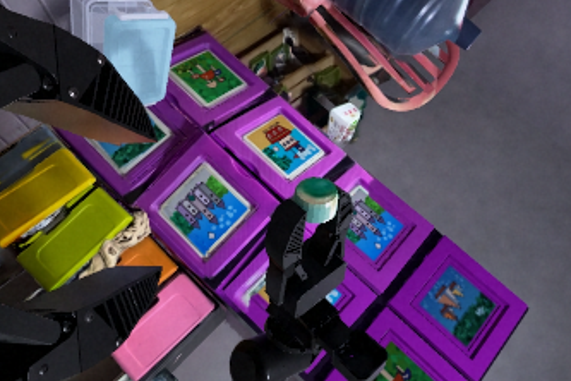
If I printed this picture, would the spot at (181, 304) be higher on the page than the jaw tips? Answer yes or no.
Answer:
no
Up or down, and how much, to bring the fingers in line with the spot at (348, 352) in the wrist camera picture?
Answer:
7.0 inches down
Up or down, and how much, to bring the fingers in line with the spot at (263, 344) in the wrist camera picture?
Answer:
7.9 inches down
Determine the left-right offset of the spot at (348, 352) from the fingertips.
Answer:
4.8 inches to the right
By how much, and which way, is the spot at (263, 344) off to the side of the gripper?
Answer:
0.3 inches to the right
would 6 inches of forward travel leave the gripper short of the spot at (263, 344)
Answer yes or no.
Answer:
yes
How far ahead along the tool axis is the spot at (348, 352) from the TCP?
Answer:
~8.8 inches
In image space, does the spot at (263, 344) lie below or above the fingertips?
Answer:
below
